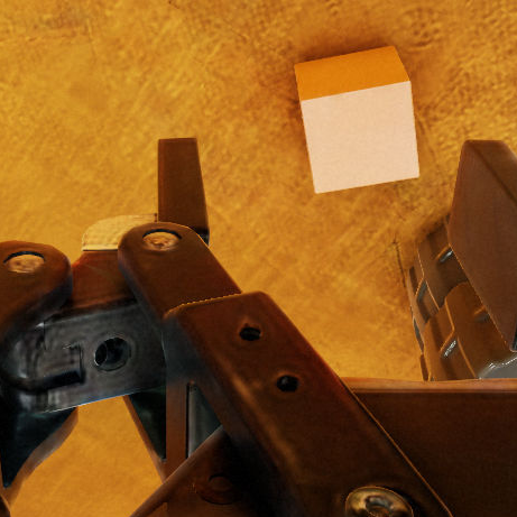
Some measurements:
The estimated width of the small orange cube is 2.5 centimetres.
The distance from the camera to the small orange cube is 21.0 centimetres.
